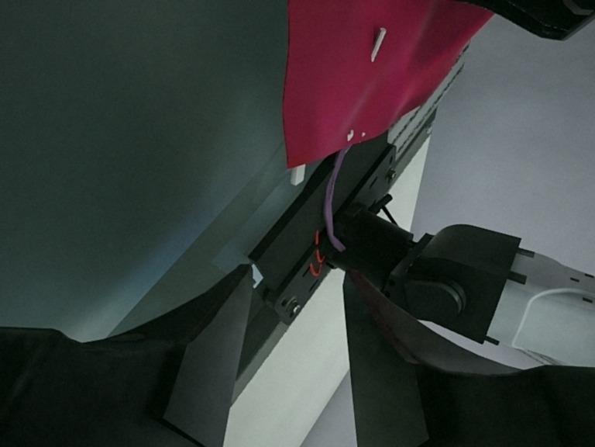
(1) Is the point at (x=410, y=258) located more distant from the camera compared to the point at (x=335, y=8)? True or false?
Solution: True.
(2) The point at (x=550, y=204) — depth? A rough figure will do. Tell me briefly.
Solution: Around 56 centimetres.
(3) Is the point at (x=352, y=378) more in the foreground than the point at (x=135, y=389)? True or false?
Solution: False.
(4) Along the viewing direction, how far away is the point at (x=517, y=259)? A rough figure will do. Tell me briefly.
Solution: I'd estimate 26 centimetres.
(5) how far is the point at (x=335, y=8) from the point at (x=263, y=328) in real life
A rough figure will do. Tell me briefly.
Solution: 27 centimetres
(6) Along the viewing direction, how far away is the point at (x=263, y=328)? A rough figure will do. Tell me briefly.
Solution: The camera is 34 centimetres from the point at (x=263, y=328).
